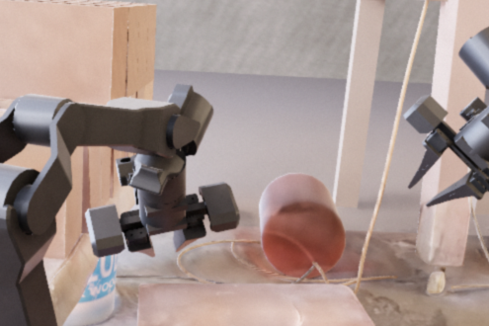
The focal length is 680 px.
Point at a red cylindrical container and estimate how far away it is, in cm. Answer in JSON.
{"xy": [319, 228], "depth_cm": 211.4}
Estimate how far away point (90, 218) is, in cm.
82.9
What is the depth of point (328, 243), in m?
2.128
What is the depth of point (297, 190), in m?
2.269
